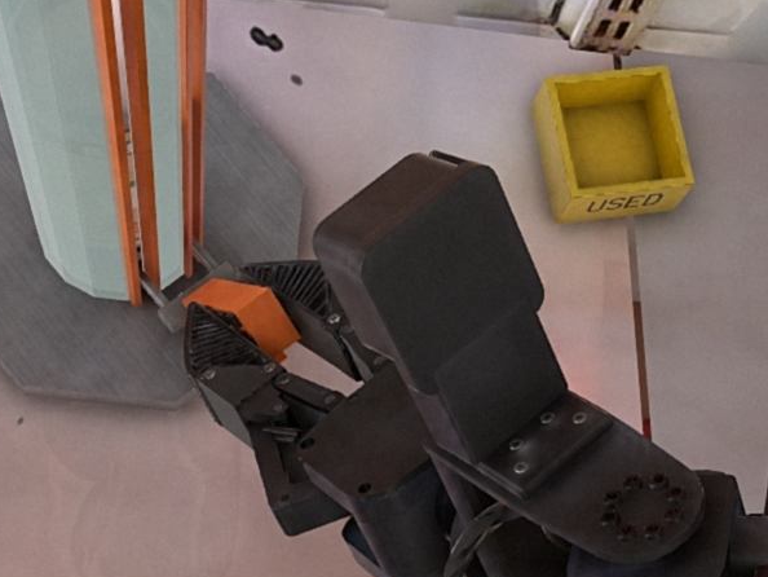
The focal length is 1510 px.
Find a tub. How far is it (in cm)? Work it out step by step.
Pixel: (612, 141)
Endpoints: (603, 71), (620, 215)
Size in pixels = √((620 − 603)² + (215 − 71)²) = 145 px
Real size ≈ 6.7 cm
Depth = focal length × real size ÷ size in pixels = 1510 × 6.7 ÷ 145 = 69.8 cm
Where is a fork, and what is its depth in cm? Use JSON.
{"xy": [243, 308], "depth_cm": 56.2}
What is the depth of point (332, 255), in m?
0.387
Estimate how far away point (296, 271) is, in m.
0.583
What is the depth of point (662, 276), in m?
0.719
